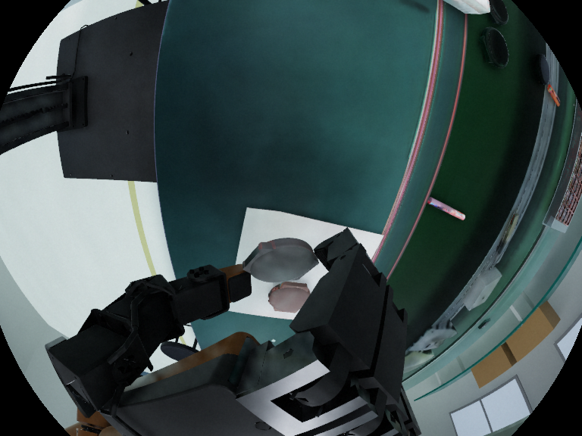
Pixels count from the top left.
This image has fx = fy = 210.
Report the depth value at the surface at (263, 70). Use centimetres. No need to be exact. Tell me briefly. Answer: The surface at (263, 70) sits 14 cm from the camera.
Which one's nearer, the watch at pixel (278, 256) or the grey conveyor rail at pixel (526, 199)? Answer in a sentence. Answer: Checking the watch at pixel (278, 256) against the grey conveyor rail at pixel (526, 199), the one with less depth is the watch.
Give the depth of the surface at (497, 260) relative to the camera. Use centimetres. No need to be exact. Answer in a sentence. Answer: Looking through the camera, the surface at (497, 260) is about 30 cm away.
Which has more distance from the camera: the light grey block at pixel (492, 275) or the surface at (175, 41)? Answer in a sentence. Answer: Given the surface at (175, 41) and the light grey block at pixel (492, 275), the farther one from the lens is the light grey block at pixel (492, 275).
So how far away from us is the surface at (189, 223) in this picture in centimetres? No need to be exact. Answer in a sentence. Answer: The surface at (189, 223) lies at roughly 21 cm from the camera.
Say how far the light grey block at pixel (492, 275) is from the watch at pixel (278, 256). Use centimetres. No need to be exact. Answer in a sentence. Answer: The straight-line distance between the light grey block at pixel (492, 275) and the watch at pixel (278, 256) is 49 cm.
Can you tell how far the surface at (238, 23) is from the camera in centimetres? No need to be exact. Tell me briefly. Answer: The camera depth at the surface at (238, 23) is 12 cm.
